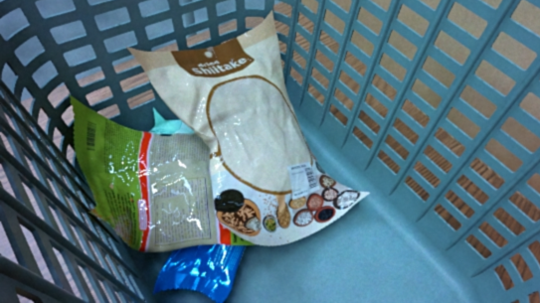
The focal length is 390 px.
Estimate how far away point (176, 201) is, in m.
0.330
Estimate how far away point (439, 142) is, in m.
0.322
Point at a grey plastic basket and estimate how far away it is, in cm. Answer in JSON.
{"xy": [396, 251], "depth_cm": 37.4}
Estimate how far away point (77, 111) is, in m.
0.331
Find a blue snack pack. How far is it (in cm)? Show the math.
Pixel: (215, 278)
Edge pixels: (164, 265), (235, 274)
Apparent size = sqrt((235 - 164)^2 + (274 - 265)^2) = 72 px
True size ≈ 6.0 cm
Depth = focal length * true size / apparent size = 390 * 6.0 / 72 = 32.5 cm
